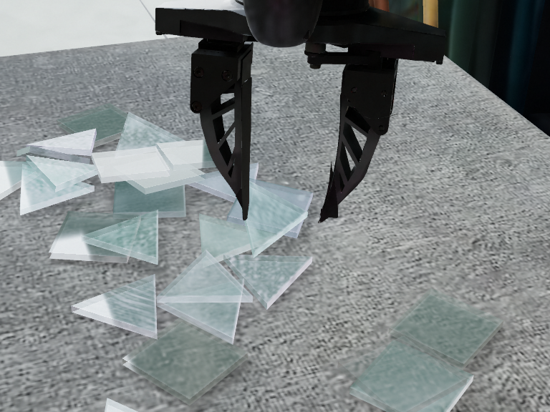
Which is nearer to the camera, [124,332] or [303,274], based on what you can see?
[124,332]

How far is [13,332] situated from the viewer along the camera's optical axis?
54.4 cm

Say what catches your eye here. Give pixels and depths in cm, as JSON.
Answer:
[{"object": "glass square", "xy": [167, 358], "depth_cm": 52.1}, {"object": "small glass triangle", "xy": [215, 285], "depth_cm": 57.1}]

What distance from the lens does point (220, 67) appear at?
1.583 feet

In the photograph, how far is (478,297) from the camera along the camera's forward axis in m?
0.587

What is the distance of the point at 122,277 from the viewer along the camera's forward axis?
592 millimetres

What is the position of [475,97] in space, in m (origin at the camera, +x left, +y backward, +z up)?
(-0.178, -0.832, 0.096)

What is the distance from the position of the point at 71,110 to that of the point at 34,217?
16.4 cm

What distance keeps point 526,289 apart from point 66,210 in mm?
314

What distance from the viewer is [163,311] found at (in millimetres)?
564

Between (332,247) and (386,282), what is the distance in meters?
0.049

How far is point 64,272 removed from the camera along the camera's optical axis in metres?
0.594

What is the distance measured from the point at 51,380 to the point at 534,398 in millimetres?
263

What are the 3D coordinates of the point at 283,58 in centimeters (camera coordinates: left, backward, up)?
(-0.8, -89.1, 14.0)

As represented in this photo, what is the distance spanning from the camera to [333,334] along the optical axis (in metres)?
0.552

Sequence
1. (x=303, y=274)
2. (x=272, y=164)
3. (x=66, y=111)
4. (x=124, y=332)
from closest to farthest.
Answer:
(x=124, y=332)
(x=303, y=274)
(x=272, y=164)
(x=66, y=111)

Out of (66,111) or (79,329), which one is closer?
(79,329)

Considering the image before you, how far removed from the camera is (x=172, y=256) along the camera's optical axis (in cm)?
61.3
